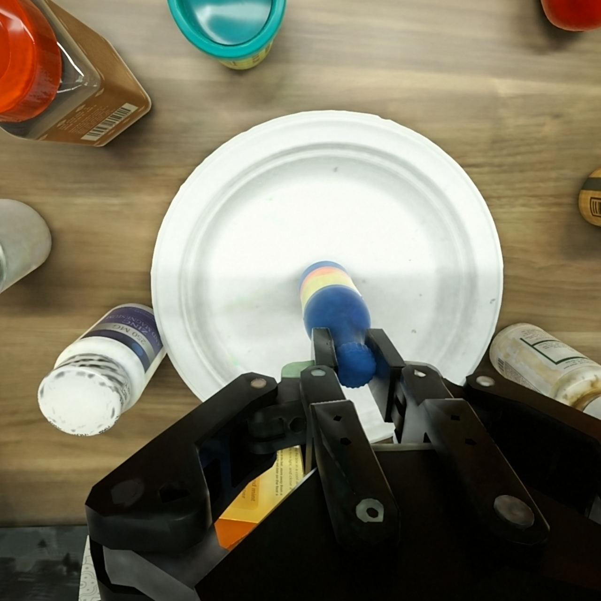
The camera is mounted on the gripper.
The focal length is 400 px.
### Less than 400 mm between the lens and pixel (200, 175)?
Yes

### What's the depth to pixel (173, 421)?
Roughly 298 mm

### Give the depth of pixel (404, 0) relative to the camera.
Roughly 221 mm

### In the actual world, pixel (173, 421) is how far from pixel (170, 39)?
Roughly 245 mm

